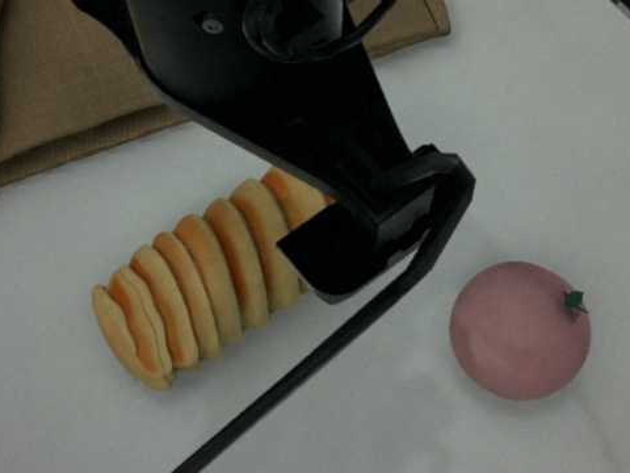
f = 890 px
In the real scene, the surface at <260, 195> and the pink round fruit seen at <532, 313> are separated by 132 mm, point to point.
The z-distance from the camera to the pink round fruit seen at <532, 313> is 374 mm.
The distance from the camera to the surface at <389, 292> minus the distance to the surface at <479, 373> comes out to -162 mm.
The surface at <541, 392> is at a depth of 383 mm.
